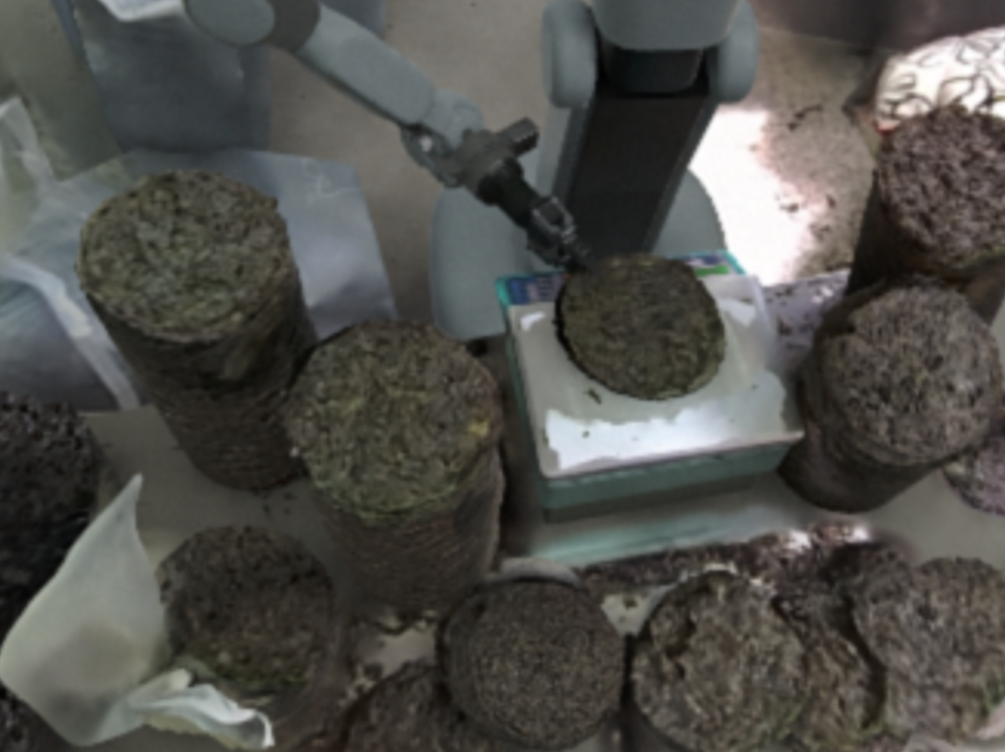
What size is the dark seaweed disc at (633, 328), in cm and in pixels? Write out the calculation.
Actual size: about 20.8 cm
Edges: (555, 338), (720, 317)
Apparent size = sqrt((720 - 555)^2 + (338 - 317)^2) = 166 px
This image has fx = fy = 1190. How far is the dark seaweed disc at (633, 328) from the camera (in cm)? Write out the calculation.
Distance = focal length * actual size / apparent size = 1190 * 20.8 / 166 = 149.1 cm
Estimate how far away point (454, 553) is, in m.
1.316
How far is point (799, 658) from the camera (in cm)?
142.1
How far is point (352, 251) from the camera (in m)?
2.115
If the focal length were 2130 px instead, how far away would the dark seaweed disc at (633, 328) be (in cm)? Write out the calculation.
Distance = focal length * actual size / apparent size = 2130 * 20.8 / 166 = 266.9 cm
